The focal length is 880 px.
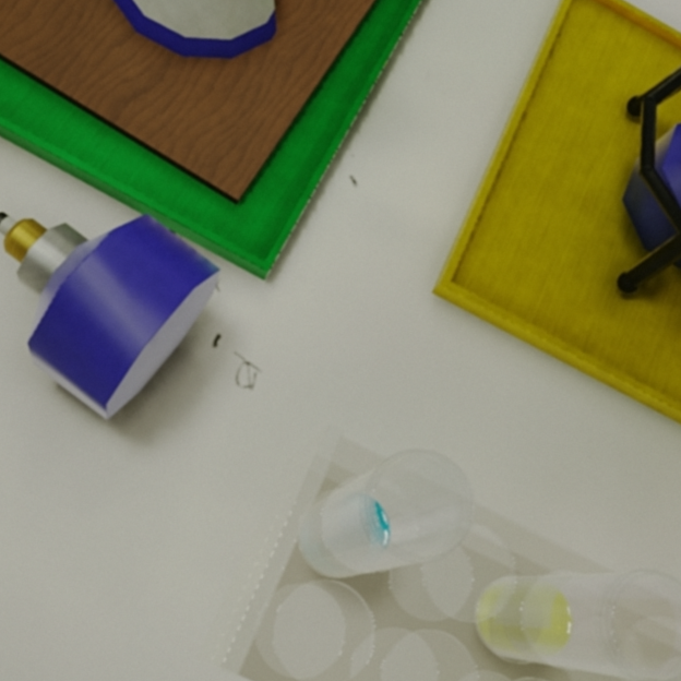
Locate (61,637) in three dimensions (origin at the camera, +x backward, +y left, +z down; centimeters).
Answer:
(-31.6, 10.0, 10.7)

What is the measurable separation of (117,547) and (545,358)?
200 mm

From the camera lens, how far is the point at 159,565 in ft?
1.086

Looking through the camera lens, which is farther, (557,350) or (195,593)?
(557,350)

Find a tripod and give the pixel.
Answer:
[635,107]

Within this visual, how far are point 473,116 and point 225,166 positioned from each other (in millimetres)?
129

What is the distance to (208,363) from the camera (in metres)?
0.358

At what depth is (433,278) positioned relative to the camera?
1.293 feet

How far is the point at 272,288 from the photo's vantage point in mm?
374

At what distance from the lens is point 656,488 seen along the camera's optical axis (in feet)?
1.282

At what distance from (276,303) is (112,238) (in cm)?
9.3

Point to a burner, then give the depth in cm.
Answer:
(80,314), 28.9 cm

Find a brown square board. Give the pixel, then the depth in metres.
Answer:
(76, 55), 0.372 metres

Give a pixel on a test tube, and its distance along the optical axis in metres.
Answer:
(582, 618), 0.253 metres

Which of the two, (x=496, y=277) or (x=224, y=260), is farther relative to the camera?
(x=496, y=277)

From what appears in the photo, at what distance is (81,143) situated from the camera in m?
0.367

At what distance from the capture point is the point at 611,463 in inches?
15.32

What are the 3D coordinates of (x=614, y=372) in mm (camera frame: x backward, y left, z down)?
(-389, -122, 14)

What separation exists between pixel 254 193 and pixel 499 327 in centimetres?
12.4

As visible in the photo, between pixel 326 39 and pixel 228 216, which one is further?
pixel 326 39

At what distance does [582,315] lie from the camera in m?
0.402
